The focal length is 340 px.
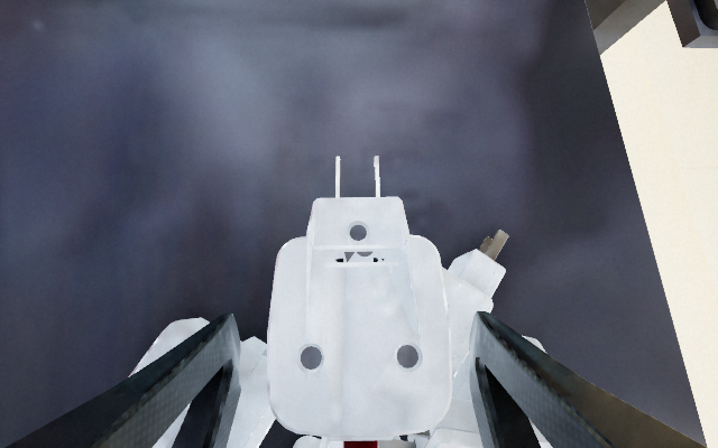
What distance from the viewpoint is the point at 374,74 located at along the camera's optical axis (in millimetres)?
193

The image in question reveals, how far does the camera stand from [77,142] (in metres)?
0.161

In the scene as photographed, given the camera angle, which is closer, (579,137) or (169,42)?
(169,42)

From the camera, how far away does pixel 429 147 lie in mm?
189

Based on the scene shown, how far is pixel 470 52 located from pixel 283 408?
21.6 cm

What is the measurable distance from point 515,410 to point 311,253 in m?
0.064

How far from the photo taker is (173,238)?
0.158 metres

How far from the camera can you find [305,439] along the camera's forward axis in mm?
142

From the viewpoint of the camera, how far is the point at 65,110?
0.535ft

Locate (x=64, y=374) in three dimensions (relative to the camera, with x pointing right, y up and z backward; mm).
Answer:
(-122, -63, -140)

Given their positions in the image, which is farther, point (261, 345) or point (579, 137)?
point (579, 137)

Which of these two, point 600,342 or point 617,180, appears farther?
point 617,180

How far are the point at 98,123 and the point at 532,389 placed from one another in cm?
20.5

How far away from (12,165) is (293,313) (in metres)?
0.169

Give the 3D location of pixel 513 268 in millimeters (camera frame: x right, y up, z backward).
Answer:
(82, -24, -180)

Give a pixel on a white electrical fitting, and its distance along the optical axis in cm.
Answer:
[381,285], 8.6 cm

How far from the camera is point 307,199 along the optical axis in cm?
17.2

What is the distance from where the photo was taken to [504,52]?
0.693 ft
